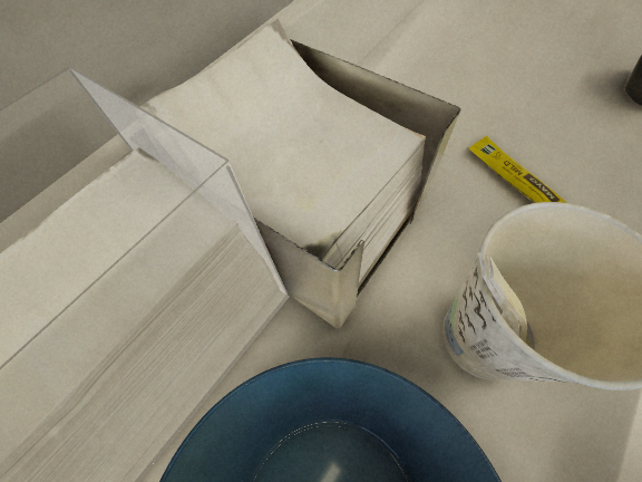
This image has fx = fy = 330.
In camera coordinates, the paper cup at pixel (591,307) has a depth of 0.191 m.
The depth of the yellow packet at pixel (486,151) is 0.329 m.
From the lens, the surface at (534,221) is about 0.181 m away.
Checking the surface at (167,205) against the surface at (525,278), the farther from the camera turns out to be the surface at (525,278).
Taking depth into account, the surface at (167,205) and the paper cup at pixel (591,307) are 0.245 m apart.
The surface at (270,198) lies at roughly 0.217 m from the camera.
